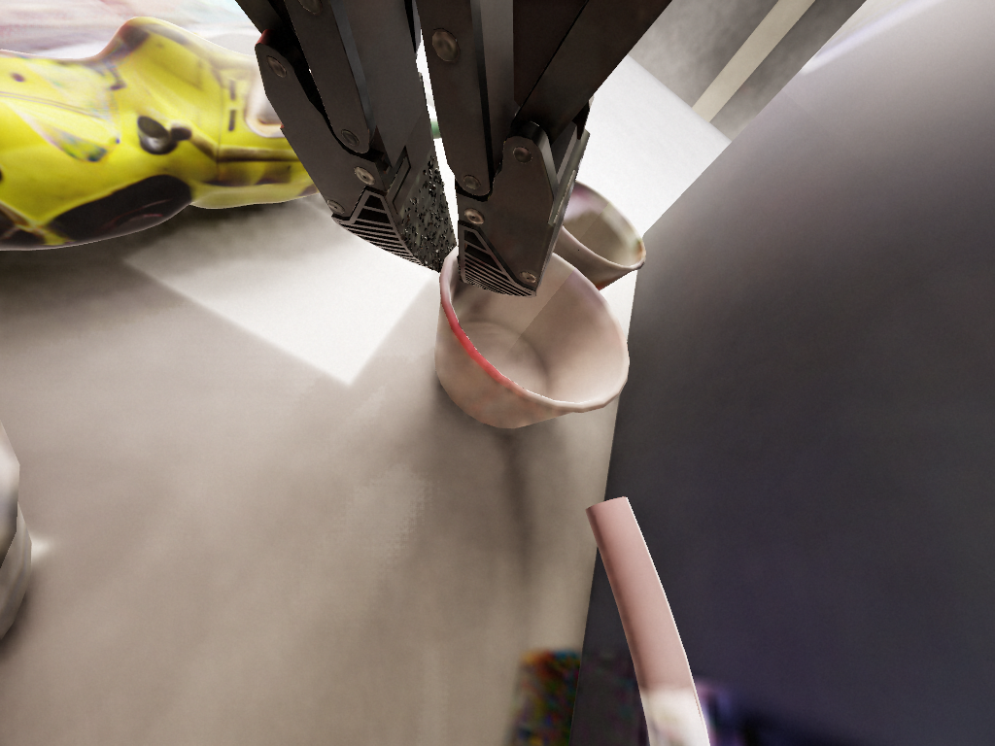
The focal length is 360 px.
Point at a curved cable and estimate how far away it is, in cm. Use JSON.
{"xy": [607, 521], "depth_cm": 8.2}
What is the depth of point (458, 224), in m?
0.092
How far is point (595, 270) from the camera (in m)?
0.215
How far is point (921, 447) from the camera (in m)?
0.082
